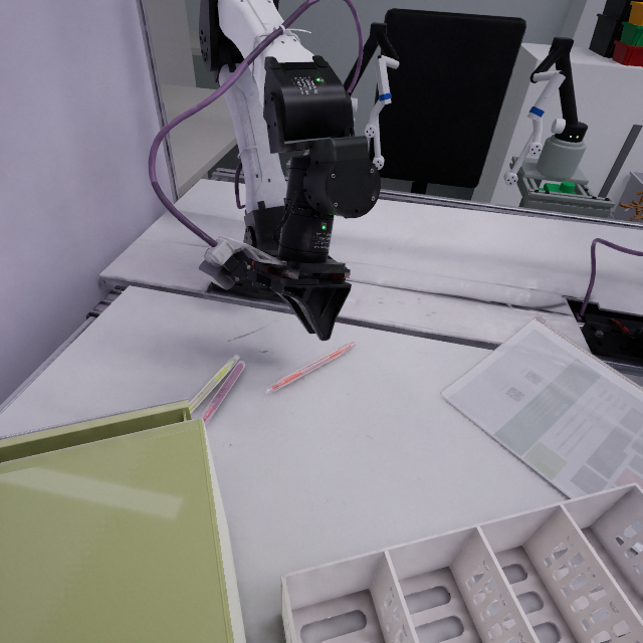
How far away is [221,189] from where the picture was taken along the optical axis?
1.004m

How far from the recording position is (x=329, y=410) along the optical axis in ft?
1.765

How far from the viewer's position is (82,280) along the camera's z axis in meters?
0.695

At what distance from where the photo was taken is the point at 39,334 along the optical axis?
0.623m

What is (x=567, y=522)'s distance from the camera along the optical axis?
35.6 centimetres

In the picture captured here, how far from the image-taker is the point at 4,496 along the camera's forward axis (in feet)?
0.793

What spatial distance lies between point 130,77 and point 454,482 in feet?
2.654

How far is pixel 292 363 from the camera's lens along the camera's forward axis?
0.597 metres

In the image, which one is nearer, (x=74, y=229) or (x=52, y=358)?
(x=52, y=358)

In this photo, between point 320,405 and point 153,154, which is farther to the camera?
point 320,405

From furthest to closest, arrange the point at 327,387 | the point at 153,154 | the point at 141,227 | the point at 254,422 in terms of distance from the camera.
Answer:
the point at 141,227 > the point at 327,387 > the point at 254,422 > the point at 153,154

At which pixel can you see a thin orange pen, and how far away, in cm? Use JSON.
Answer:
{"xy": [326, 360], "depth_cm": 59.3}

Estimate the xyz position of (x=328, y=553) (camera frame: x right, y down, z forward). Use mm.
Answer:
(6, 226, 409)

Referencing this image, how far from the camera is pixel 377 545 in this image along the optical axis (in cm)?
41.7

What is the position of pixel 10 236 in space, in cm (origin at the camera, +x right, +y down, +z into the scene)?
(-40.5, -11.1, 54.6)

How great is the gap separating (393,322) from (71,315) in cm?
52.1

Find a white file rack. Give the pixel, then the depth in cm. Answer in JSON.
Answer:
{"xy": [346, 584], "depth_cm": 35.8}

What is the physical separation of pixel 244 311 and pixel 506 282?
47.1 centimetres

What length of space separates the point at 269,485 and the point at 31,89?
1.898 feet
